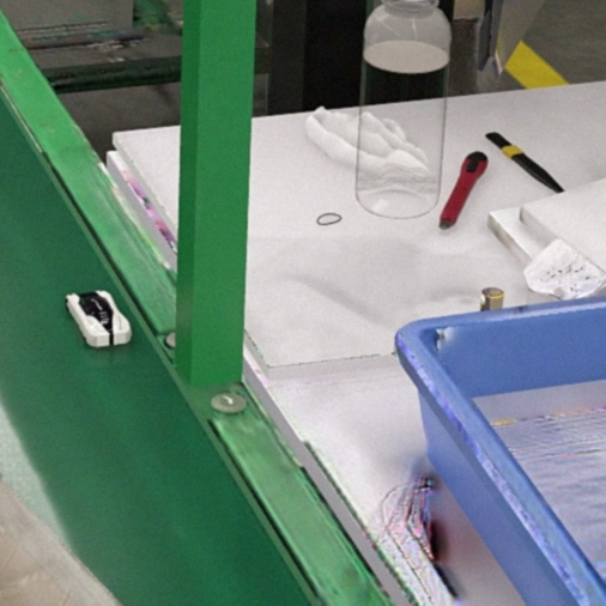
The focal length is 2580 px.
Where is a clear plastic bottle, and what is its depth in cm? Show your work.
Position in the image: (404, 145)
Opposite edges: (394, 218), (410, 1)
Size in pixels = √((410 − 394)² + (218 − 1)²) = 218 px
Physical size ≈ 16.5 cm
Distance = focal length × physical size ÷ size in pixels = 2580 × 16.5 ÷ 218 = 195.3 cm
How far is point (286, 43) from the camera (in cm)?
240.3
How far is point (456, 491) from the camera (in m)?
1.567
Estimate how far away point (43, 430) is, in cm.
167.3
